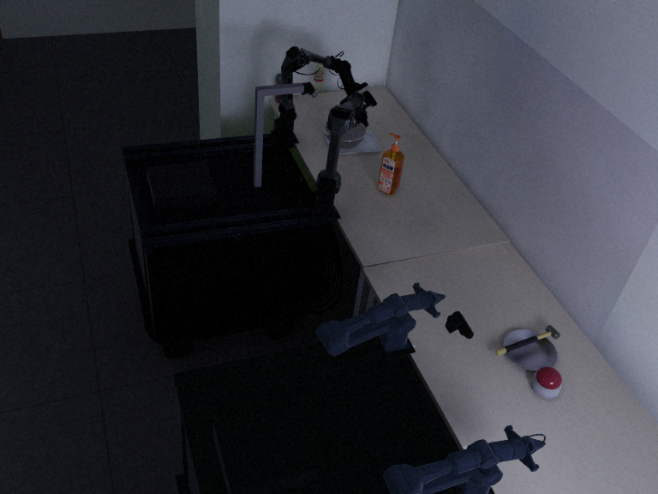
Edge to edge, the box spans 0.27 m.
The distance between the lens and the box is 3.00 m.
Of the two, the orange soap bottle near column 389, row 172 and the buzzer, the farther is the orange soap bottle.
